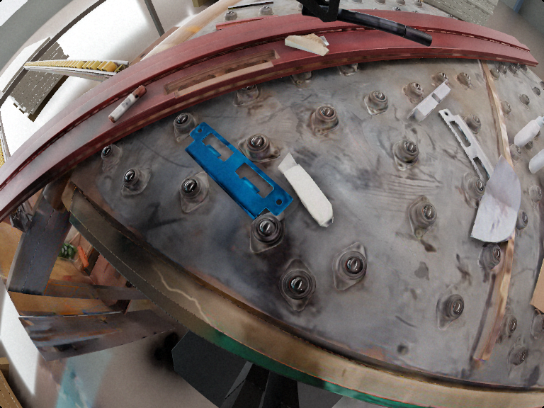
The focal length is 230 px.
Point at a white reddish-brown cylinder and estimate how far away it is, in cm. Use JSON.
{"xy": [126, 106], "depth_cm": 22.1}
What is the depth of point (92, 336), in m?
0.496
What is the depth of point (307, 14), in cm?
18.6
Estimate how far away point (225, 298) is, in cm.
20.3
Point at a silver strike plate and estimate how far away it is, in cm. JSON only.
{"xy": [472, 154], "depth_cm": 22.0}
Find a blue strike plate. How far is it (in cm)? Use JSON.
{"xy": [249, 196], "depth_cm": 21.9}
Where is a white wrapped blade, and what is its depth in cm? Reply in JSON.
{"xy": [292, 173], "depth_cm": 22.4}
